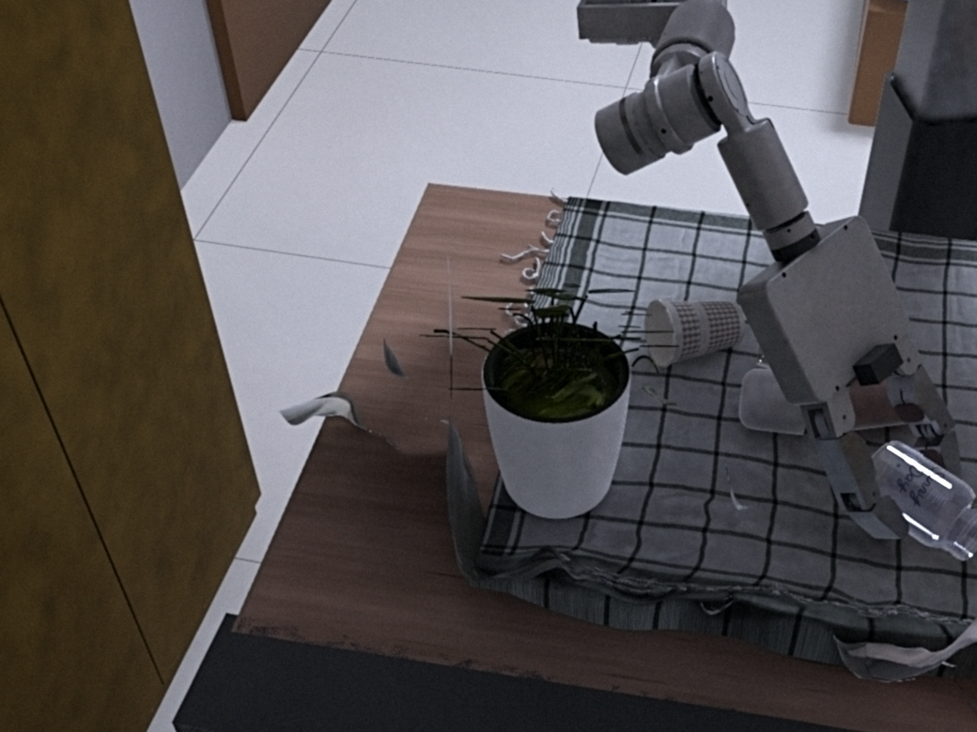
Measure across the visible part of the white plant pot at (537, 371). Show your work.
Physical span ≈ 19.7 cm
Edge pixels: (500, 470), (587, 295)
Span in the image = √((587 − 500)² + (470 − 295)²) = 195 px
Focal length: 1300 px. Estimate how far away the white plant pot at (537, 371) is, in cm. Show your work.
Depth = focal length × physical span / span in the image = 1300 × 19.7 / 195 = 131.3 cm
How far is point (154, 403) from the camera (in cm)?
179.1
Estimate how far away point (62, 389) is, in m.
1.555
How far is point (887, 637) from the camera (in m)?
1.149
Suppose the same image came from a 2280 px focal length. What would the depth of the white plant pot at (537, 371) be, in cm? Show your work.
Depth = focal length × physical span / span in the image = 2280 × 19.7 / 195 = 230.3 cm
